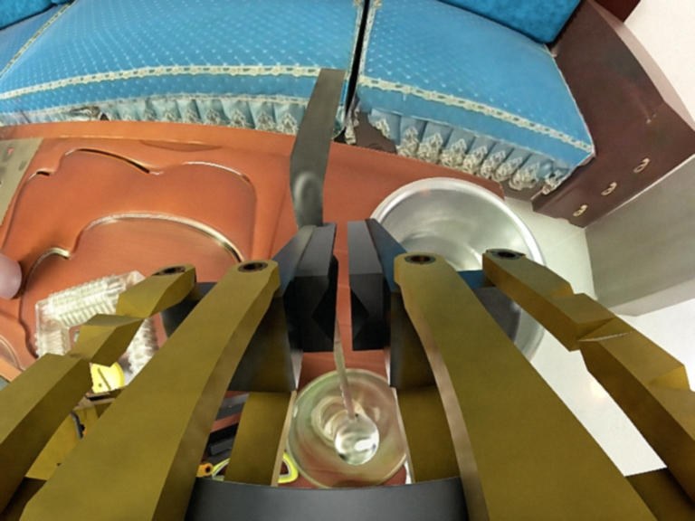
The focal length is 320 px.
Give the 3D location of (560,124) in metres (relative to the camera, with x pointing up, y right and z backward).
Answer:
(0.412, 0.645, -0.747)

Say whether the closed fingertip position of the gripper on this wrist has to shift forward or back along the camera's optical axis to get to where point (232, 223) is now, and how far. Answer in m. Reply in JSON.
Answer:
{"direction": "forward", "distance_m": 0.222}

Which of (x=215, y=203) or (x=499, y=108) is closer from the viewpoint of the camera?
(x=215, y=203)

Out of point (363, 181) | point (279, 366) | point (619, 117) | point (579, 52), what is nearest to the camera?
point (279, 366)

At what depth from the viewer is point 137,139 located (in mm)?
375

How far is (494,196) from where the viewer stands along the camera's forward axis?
0.34 metres

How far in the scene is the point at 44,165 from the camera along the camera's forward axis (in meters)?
0.34

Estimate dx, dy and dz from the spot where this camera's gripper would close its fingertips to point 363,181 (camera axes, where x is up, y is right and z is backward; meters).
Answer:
(0.095, 0.022, -0.262)

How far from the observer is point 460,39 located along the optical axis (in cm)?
78.1

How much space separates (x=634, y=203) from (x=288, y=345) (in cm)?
138.2

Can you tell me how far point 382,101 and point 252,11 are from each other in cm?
49.7

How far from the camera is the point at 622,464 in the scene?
806mm

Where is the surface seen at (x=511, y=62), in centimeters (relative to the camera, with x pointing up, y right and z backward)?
(63.8, 53.0, -78.8)

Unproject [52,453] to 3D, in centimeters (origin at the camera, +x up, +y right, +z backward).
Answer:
(-9.5, -14.6, -8.5)

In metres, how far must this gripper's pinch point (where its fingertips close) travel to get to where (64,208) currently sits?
0.46

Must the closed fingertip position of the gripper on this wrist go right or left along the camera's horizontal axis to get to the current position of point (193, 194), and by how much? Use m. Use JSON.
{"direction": "left", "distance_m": 0.193}

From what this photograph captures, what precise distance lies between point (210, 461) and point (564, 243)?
136.3cm

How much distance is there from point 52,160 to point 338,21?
2.679ft

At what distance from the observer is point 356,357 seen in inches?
12.78

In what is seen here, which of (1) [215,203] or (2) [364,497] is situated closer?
(2) [364,497]

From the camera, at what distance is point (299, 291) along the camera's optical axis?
7.1cm

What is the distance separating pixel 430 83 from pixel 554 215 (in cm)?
81.1

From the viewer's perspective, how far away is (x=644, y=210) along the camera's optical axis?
797mm

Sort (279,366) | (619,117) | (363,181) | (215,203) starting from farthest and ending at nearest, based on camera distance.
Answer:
1. (619,117)
2. (363,181)
3. (215,203)
4. (279,366)

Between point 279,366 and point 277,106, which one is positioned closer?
point 279,366

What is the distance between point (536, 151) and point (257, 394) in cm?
104.3

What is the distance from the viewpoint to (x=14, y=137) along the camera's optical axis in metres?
0.35
